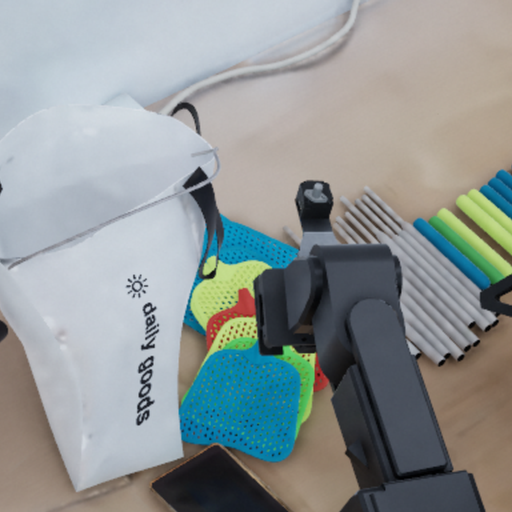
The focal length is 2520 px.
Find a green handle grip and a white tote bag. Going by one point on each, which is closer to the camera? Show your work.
Green handle grip: at (448, 232), depth ≈ 238.3 cm
White tote bag: at (74, 294), depth ≈ 200.4 cm
Depths: 200.4 < 238.3
Closer to the camera: white tote bag
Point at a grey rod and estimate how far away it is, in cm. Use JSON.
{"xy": [422, 238], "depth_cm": 238.1}
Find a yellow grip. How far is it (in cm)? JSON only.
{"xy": [484, 250], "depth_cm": 237.1}
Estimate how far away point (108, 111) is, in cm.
210.4
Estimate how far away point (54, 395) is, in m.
2.11
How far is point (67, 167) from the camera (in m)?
2.15
